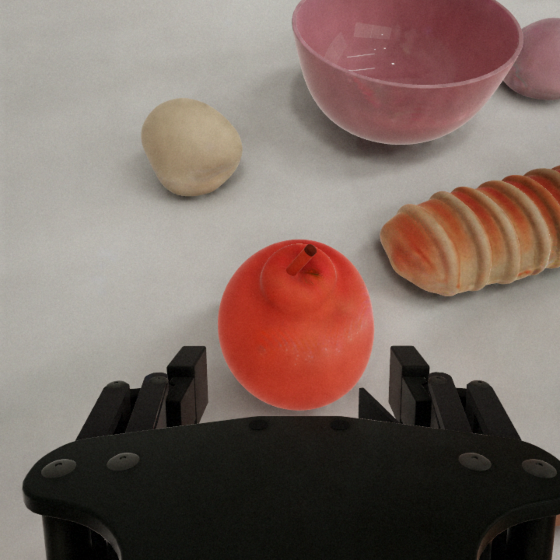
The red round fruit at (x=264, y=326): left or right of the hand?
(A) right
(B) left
B
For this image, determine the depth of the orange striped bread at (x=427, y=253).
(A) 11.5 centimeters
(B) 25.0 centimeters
B
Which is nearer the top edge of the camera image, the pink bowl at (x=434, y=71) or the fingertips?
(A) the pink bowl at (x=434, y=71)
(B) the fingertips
A
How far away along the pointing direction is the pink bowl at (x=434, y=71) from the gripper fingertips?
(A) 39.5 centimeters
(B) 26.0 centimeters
B
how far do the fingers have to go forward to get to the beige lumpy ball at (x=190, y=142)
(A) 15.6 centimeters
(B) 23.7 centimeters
A
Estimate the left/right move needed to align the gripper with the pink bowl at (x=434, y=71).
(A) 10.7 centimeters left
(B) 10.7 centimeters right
B
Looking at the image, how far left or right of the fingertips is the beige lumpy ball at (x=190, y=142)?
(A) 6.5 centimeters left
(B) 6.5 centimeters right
A
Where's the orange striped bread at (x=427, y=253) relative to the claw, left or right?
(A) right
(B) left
A
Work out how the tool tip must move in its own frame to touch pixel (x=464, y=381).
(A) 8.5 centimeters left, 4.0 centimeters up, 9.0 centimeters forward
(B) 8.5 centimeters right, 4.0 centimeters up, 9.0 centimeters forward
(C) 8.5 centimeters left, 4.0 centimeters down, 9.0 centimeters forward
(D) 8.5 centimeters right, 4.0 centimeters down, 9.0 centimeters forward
D
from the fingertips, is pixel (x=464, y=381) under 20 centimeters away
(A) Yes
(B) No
A
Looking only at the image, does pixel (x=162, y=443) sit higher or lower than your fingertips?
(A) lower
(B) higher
A
